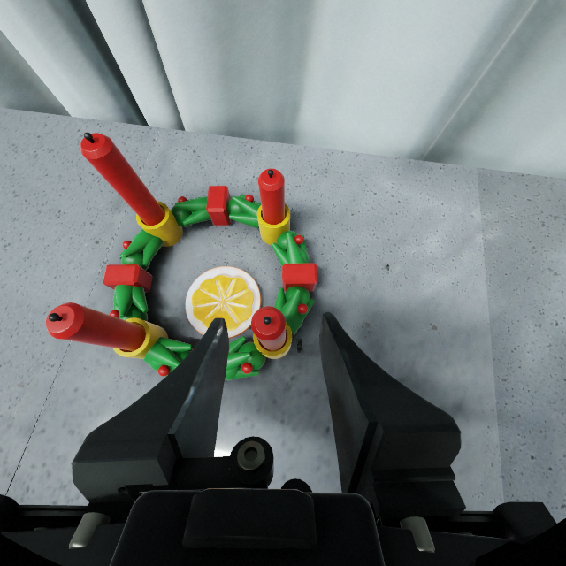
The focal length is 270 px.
Question: Am I closer to the wreath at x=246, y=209 or to pixel x=549, y=271?
Answer: Measured against the wreath and pixel x=549, y=271, the gripper tips sit closer to the wreath.

Question: how much to nudge the hand left or right for pixel x=380, y=204
Answer: Laterally, pixel x=380, y=204 lies away from the gripper tips by 0.087 m right.

Question: left/right distance from the fingertips to pixel x=485, y=26
Answer: With respect to the gripper tips, the lateral displacement of pixel x=485, y=26 is 0.124 m right.

Question: Does the TCP fall short of pixel x=380, y=204 after 0.27 m along its heading? Yes or no?
Answer: no

